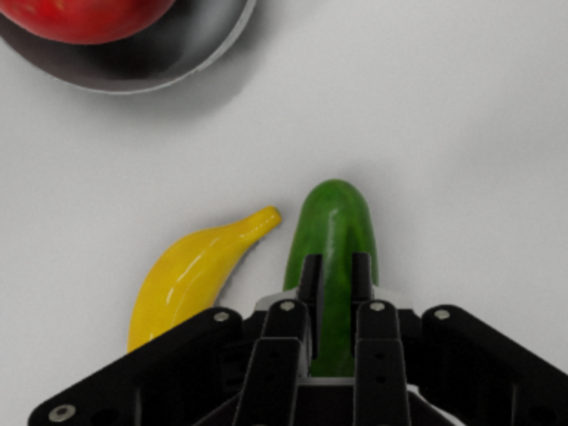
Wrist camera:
The spot at [355, 119] or the spot at [493, 382], farther from camera?

The spot at [355, 119]

Out of the spot at [555, 228] and the spot at [516, 392], which one is the farther away?

The spot at [555, 228]

Roughly how far is the spot at [355, 119] from the spot at [555, 228] in the actual scene? Report lengths in cm.

11.1 cm

Work out how far the spot at [432, 82] is from the camera's viewpoint. Report lengths in cm.

26.4 cm

